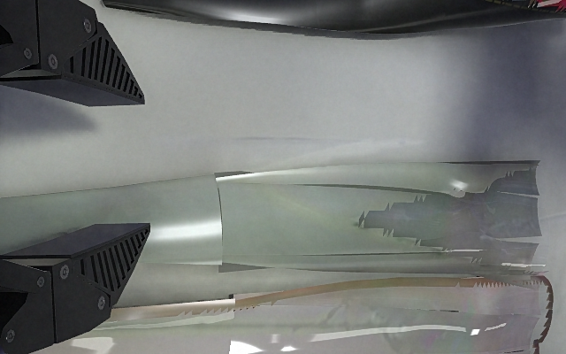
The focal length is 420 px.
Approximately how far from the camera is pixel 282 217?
0.942 feet

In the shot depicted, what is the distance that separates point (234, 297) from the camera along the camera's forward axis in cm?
27.8

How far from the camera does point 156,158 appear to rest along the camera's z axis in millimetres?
261

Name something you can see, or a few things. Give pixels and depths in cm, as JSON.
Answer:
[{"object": "translucent bouquet sleeve", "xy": [470, 217], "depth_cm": 34.4}]

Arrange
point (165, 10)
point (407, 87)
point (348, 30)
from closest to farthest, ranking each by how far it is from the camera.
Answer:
point (165, 10) < point (348, 30) < point (407, 87)

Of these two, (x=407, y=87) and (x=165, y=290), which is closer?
(x=165, y=290)

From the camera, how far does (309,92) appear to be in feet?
0.995

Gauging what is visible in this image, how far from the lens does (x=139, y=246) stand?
19.0cm

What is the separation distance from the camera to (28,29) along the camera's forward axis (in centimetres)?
11.9

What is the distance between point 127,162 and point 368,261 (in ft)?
0.608

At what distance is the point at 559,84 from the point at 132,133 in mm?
406

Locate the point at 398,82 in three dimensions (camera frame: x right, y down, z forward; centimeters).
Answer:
(9.2, -7.5, 33.7)

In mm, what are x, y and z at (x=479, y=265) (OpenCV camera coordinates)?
(164, 74, 354)

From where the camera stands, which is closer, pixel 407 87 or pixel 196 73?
pixel 196 73

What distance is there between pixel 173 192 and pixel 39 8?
0.147m

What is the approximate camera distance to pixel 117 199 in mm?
244

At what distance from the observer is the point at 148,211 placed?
0.247 m

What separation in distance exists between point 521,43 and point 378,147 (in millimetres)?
189
